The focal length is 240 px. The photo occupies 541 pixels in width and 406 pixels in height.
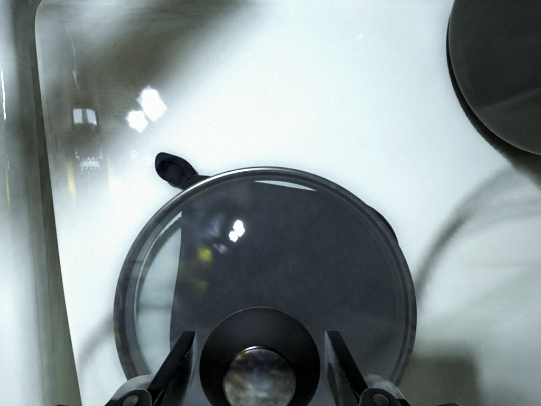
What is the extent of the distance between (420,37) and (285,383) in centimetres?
25.0

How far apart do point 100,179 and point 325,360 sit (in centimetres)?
17.4

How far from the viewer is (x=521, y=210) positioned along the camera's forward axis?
19.3 centimetres

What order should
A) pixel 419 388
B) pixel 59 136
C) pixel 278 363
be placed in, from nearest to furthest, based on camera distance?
pixel 278 363
pixel 59 136
pixel 419 388

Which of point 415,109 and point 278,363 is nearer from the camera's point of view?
point 278,363

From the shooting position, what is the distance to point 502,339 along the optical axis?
188 millimetres

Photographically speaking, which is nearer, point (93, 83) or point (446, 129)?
point (93, 83)

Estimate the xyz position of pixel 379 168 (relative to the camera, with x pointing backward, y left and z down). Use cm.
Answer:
(-18.0, -8.3, -2.6)

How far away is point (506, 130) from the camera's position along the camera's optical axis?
17.2cm

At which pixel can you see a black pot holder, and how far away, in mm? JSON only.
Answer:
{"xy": [170, 168], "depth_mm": 156}

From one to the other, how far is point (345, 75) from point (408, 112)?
0.188 feet

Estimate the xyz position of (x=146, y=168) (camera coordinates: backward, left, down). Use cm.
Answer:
(-16.1, 8.5, -2.4)

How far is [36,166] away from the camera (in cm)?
15.6

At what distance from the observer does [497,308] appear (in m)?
0.188

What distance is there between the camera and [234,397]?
0.316 ft

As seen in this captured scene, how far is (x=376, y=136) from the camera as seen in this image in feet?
0.592

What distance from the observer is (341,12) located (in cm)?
18.0

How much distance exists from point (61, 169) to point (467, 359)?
32.6 centimetres
